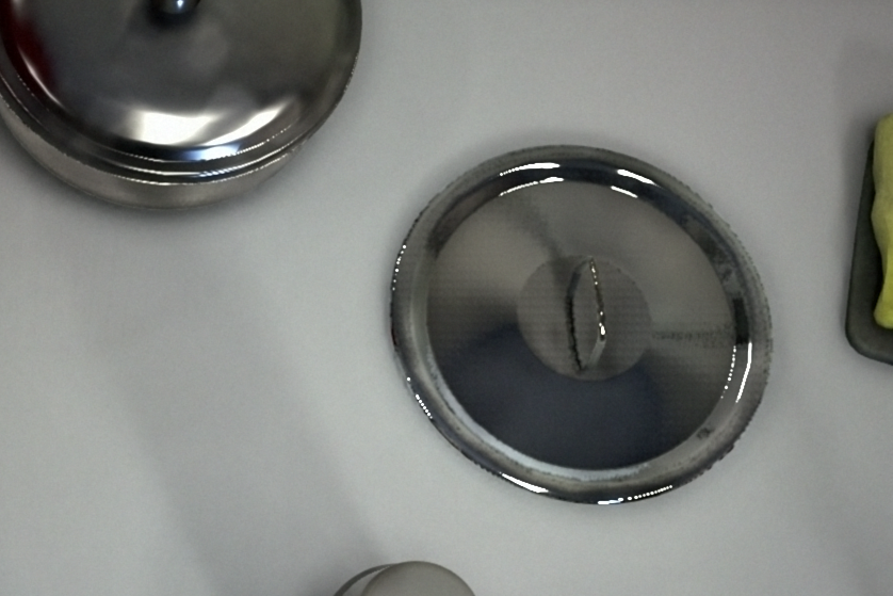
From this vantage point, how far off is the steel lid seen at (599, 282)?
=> 69.9 cm
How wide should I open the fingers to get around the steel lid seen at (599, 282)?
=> 10.0 cm
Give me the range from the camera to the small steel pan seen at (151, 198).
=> 69.7 cm
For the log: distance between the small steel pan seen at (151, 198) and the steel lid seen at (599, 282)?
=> 11.4 cm
